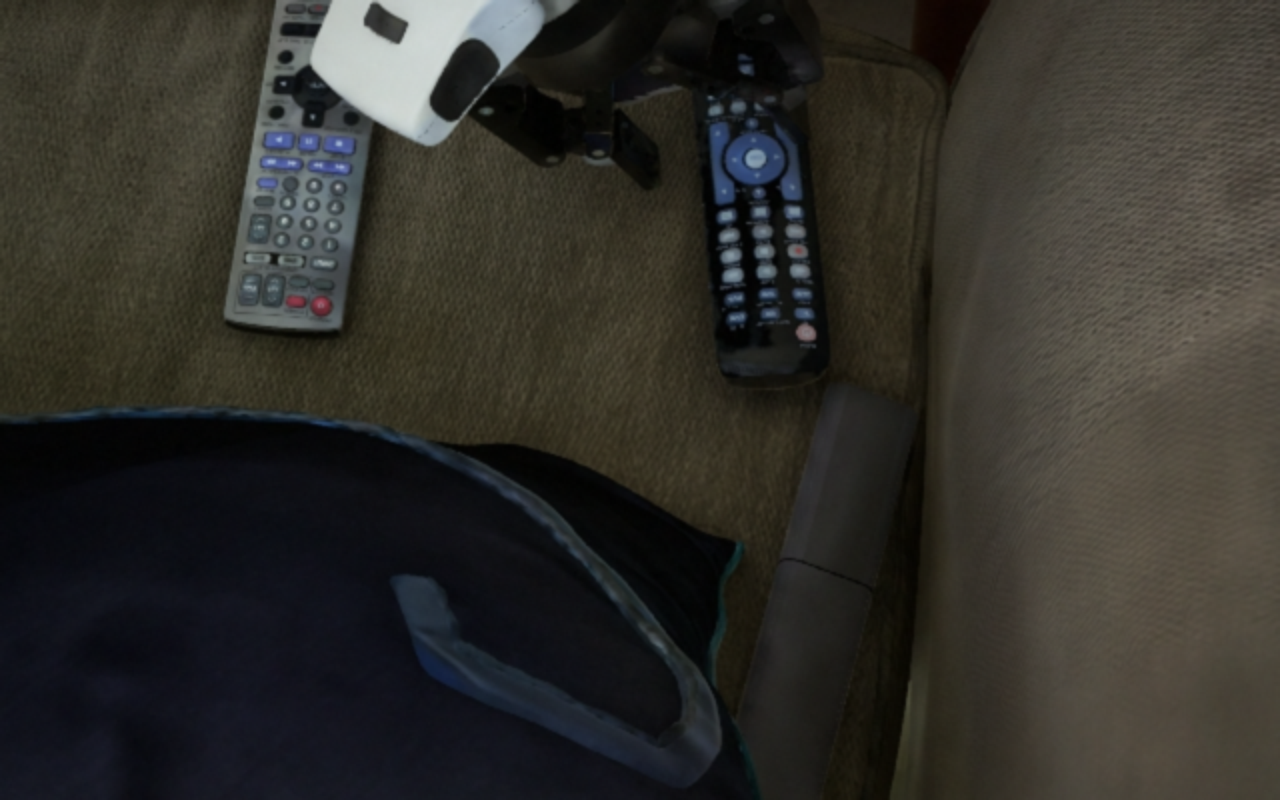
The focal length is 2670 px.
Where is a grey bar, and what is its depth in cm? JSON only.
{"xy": [787, 747], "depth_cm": 103.6}
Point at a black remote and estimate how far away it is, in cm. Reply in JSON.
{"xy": [759, 321], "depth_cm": 110.4}
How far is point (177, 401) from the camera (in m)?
1.112
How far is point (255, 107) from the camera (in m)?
1.177
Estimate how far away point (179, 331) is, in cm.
112.7
